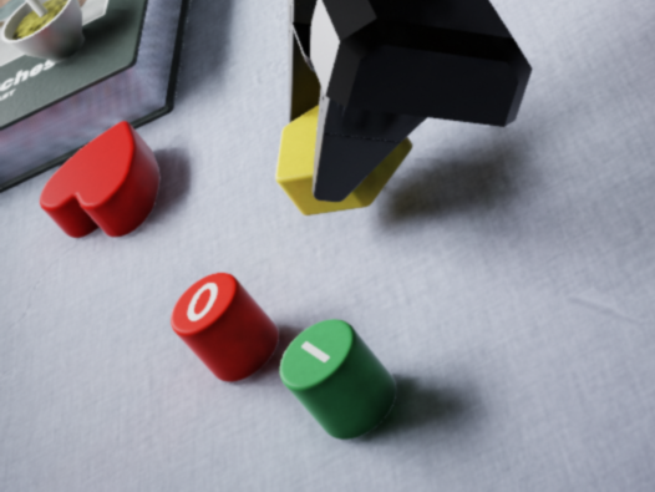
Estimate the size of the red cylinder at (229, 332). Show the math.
Physical size: about 3.9 cm
Opposite edges: (189, 287), (261, 367)
Size in pixels = sqrt((261 - 189)^2 + (367 - 287)^2) = 108 px
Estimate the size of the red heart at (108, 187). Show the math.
Physical size: about 5.3 cm
Opposite edges: (61, 229), (152, 150)
Size in pixels = sqrt((152 - 61)^2 + (229 - 150)^2) = 121 px
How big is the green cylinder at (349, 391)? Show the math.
Physical size: about 3.9 cm
Opposite edges: (299, 333), (377, 424)
Size in pixels = sqrt((377 - 299)^2 + (424 - 333)^2) = 120 px
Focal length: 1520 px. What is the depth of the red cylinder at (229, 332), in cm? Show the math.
Distance from the camera = focal length * physical size / size in pixels = 1520 * 3.9 / 108 = 54.9 cm
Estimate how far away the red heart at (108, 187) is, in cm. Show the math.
Distance from the camera = focal length * physical size / size in pixels = 1520 * 5.3 / 121 = 66.6 cm
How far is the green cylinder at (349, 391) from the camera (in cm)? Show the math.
Distance from the camera = focal length * physical size / size in pixels = 1520 * 3.9 / 120 = 49.4 cm
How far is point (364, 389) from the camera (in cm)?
48.7
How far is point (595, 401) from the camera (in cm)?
45.8
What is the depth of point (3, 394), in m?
0.610
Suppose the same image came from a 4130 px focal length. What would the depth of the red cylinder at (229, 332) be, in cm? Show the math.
Distance from the camera = focal length * physical size / size in pixels = 4130 * 3.9 / 108 = 149.1 cm
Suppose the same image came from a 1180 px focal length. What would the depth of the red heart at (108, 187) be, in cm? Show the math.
Distance from the camera = focal length * physical size / size in pixels = 1180 * 5.3 / 121 = 51.7 cm
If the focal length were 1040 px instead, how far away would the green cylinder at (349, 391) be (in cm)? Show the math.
Distance from the camera = focal length * physical size / size in pixels = 1040 * 3.9 / 120 = 33.8 cm
